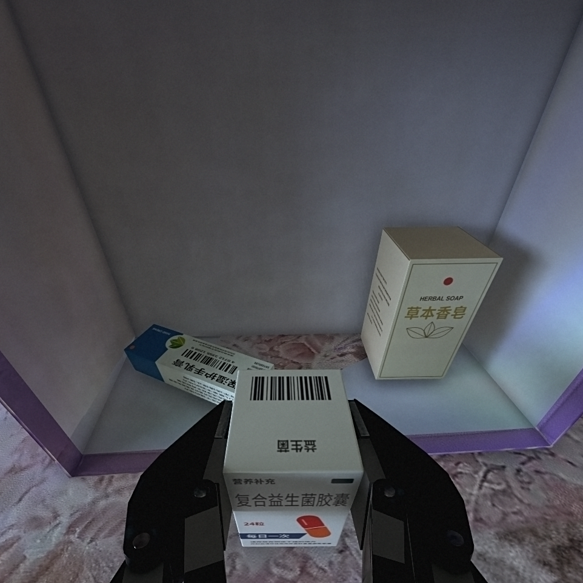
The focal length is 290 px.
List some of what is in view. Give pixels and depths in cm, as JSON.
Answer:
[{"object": "small white medicine carton", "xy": [291, 456], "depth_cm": 8.0}, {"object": "cream carton", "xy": [429, 314], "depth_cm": 18.1}]

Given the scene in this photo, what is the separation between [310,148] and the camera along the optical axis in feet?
0.64

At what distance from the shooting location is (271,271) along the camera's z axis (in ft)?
0.76

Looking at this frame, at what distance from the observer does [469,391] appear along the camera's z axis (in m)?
0.21

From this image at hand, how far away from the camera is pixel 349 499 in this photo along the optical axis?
86 mm

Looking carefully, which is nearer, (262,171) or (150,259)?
(262,171)

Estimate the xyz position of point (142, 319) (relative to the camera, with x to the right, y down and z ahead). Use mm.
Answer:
(-132, 26, 246)

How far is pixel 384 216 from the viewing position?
0.710ft

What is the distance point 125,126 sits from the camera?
0.18 m

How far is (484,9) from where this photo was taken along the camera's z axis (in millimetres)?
170

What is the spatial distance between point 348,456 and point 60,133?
235 millimetres

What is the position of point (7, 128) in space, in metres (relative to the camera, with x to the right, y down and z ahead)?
(-0.140, -0.078, 0.147)

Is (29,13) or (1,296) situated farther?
(29,13)

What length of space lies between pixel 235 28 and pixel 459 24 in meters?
0.12

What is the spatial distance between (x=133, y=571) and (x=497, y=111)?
265 millimetres

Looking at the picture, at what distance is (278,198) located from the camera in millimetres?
206

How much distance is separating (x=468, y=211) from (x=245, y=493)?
227 millimetres

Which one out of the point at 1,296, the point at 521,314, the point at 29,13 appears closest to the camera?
the point at 1,296
